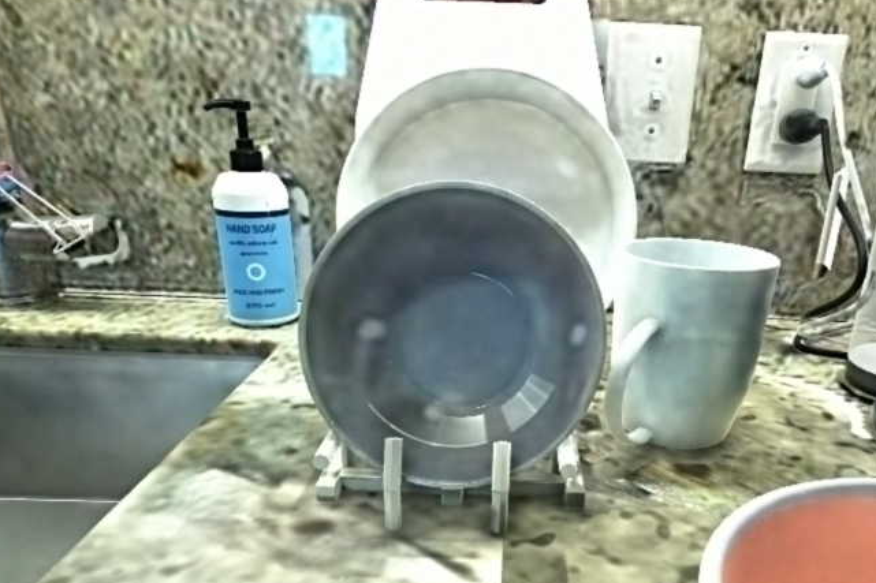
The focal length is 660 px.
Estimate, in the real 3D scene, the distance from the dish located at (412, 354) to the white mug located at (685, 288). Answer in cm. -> 15 centimetres
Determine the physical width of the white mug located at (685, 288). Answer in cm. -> 8 centimetres
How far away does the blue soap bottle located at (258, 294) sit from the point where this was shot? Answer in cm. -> 57 centimetres
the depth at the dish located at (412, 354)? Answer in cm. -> 36 centimetres
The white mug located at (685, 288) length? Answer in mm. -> 137 millimetres
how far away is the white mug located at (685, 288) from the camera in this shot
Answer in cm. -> 35 centimetres
